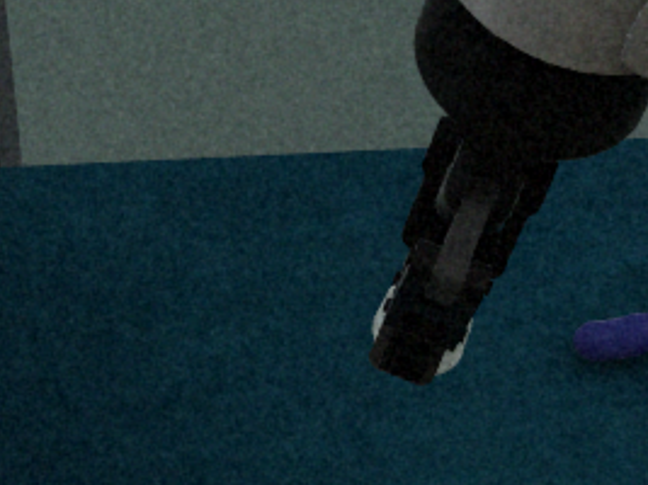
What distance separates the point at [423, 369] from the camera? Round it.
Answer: 1.4 m
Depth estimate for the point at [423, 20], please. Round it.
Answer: 1.4 m
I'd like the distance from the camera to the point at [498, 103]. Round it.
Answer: 1.3 m
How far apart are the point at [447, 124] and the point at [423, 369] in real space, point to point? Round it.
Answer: 0.1 m
